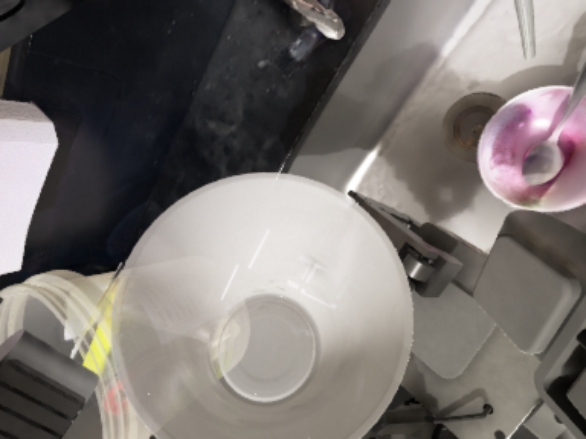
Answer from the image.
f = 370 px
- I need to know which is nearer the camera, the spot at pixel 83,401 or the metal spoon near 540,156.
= spot at pixel 83,401
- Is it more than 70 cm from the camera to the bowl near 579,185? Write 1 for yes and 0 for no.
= 0
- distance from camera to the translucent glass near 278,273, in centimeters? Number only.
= 17.7
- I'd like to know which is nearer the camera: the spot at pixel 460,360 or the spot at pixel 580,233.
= spot at pixel 580,233
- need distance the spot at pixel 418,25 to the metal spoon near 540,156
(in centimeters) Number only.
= 19.9
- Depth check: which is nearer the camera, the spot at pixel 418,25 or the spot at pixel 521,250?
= spot at pixel 521,250
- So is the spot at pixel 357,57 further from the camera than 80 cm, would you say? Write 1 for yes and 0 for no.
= 0
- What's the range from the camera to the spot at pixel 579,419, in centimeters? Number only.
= 6.4
